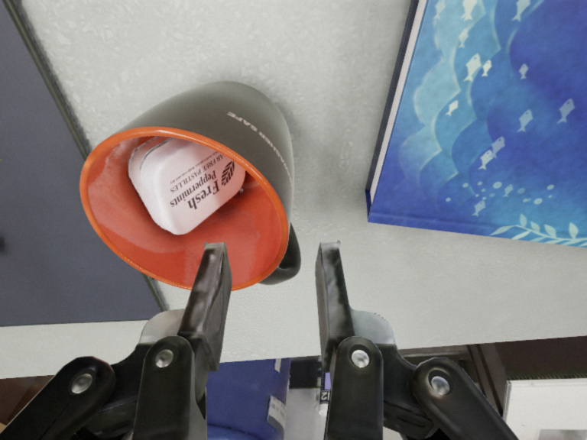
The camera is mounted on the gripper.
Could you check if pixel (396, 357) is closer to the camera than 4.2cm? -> no
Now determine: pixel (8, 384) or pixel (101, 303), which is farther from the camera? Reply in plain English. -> Comparing how far pixel (8, 384) and pixel (101, 303) are from the camera, the farther is pixel (8, 384).
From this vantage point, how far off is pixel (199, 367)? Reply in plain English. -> The depth of pixel (199, 367) is 9.2cm.
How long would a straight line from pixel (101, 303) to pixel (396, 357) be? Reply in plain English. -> In the real scene, pixel (101, 303) and pixel (396, 357) are separated by 31.9cm, point to point.
